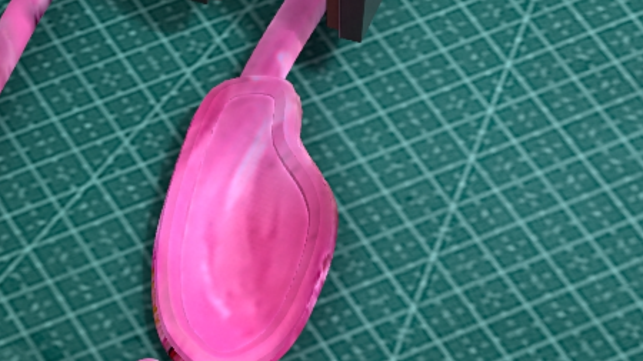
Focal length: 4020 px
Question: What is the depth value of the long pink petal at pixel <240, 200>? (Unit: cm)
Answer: Approx. 79.8cm

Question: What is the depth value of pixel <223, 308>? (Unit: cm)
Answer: Approx. 78.0cm

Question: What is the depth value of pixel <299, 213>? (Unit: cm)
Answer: Approx. 79.5cm

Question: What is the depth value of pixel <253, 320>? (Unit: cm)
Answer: Approx. 77.8cm

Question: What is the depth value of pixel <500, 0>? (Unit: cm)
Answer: Approx. 84.7cm

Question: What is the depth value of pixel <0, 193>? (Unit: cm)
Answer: Approx. 81.1cm

